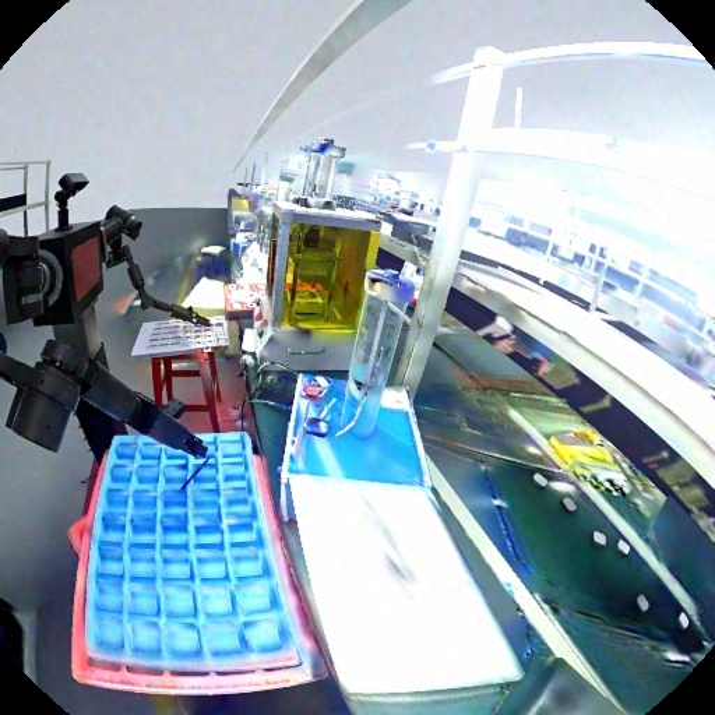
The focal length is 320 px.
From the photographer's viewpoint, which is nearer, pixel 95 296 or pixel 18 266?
pixel 18 266

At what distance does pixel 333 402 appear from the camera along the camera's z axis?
67.9 cm

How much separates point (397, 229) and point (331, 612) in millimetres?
958

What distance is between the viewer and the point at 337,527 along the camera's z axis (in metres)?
0.45

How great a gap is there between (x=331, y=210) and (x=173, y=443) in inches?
30.74

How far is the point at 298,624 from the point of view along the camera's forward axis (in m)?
0.37

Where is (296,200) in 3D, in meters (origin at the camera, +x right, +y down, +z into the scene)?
(-0.188, -0.487, 0.885)

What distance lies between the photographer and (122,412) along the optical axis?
1.036ft

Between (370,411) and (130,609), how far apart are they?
1.853ft

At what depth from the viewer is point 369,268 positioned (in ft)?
3.00

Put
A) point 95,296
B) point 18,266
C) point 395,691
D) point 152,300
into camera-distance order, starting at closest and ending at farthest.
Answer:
point 395,691 < point 18,266 < point 95,296 < point 152,300

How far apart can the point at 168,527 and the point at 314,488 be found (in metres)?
0.30

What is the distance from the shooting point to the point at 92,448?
3.173 ft

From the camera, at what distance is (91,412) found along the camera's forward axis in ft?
2.95

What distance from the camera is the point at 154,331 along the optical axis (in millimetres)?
1448

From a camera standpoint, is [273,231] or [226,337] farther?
[226,337]

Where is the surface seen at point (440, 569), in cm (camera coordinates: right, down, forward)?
(13.5, 34.3, 42.1)

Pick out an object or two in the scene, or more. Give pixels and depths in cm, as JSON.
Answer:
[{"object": "red tray", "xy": [214, 683], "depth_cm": 24.4}, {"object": "red stool", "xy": [208, 372], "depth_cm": 146.9}, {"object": "blue tray", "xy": [154, 610], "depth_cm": 31.0}, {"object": "grey tray", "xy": [172, 331], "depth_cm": 146.8}, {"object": "machine", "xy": [316, 243], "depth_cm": 84.3}]
